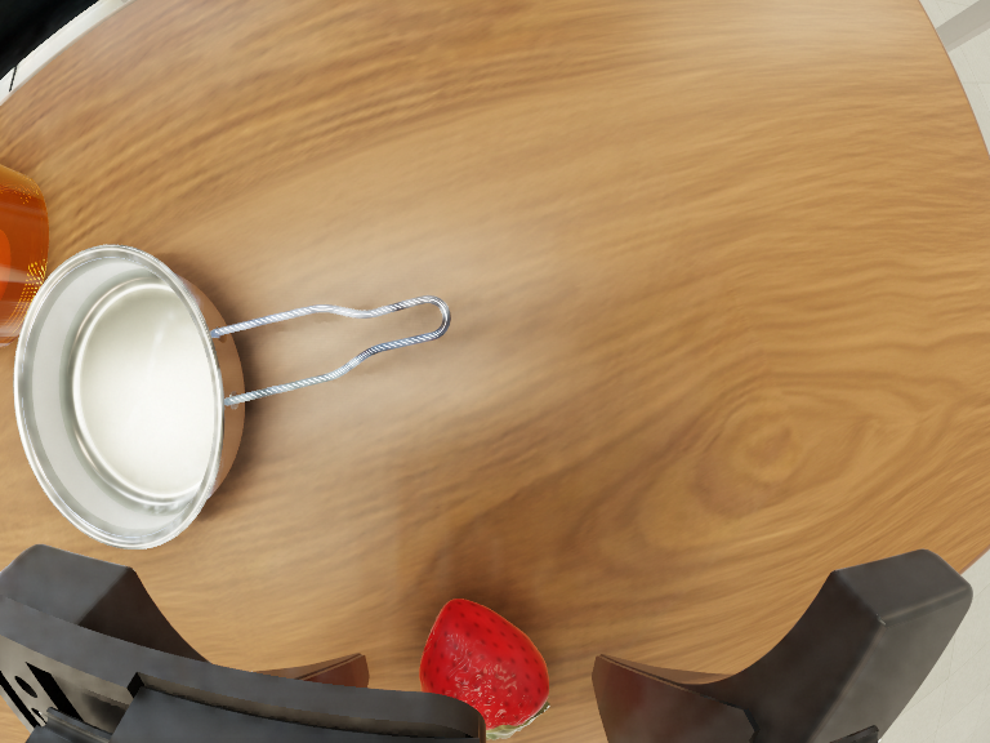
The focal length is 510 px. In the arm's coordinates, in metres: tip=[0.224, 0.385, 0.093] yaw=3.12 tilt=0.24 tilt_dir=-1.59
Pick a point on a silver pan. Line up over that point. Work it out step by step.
Silver pan: at (139, 421)
Where the gripper would land: (480, 635)
Error right in the picture ≈ -0.125 m
Error up in the picture ≈ 0.071 m
Picture right, in the arm's axes = (cos(yaw), sin(yaw)) = (cos(3.12), sin(3.12)) = (-1.000, 0.022)
Picture up, in the arm's axes = (-sin(yaw), cos(yaw)) = (-0.022, -1.000)
Move = error right × picture right + error up × picture up = -0.125 × (-1.000, 0.022) + 0.071 × (-0.022, -1.000) = (0.123, -0.074) m
New position = tip + move = (0.224, 0.385) + (0.123, -0.074) = (0.347, 0.311) m
Distance to move = √(0.123² + (-0.074)²) = 0.144 m
Lined up before the move (within 0.02 m)? 0.144 ≥ 0.02, so no
